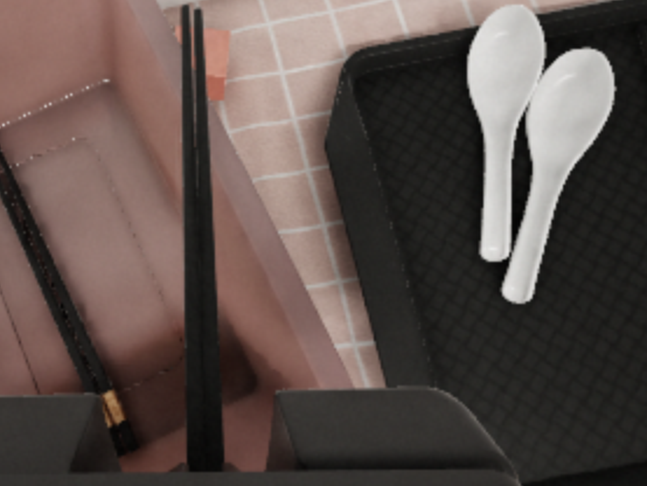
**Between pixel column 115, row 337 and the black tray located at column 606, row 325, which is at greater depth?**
the black tray located at column 606, row 325

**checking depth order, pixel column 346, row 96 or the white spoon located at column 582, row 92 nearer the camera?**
pixel column 346, row 96

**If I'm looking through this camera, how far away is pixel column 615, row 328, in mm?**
about 342 mm

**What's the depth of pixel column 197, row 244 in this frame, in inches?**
about 6.0 in

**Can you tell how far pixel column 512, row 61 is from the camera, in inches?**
about 13.6 in

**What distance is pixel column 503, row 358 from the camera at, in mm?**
about 317 mm

